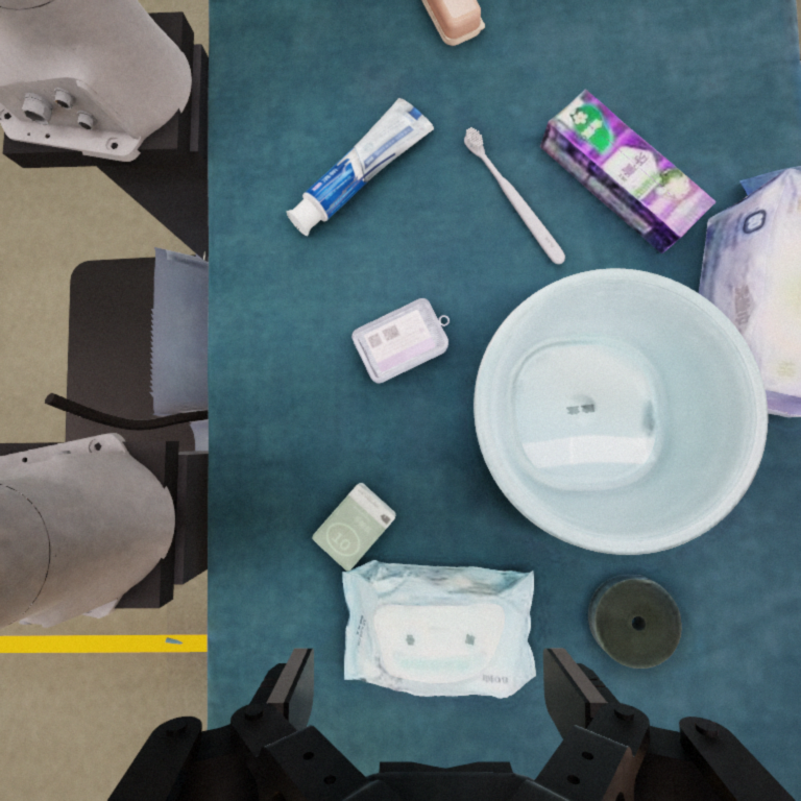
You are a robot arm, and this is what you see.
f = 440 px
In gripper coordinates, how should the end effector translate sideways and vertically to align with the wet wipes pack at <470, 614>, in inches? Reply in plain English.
Shift 2.2 inches to the right and 3.0 inches down.
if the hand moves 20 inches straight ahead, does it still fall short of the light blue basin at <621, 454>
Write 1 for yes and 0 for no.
0
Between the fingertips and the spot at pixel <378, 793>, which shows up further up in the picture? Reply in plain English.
The fingertips are further up in the picture.
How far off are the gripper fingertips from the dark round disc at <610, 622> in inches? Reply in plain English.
The dark round disc is 14.1 inches away.
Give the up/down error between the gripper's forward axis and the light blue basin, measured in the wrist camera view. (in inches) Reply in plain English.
About 2.9 inches up.
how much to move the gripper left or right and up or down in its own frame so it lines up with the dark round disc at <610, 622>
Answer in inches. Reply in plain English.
In the gripper's own frame, pointing the fingers straight at the dark round disc at <610, 622> calls for a shift of 7.9 inches to the right and 3.7 inches down.
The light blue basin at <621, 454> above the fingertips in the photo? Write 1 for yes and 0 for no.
1.
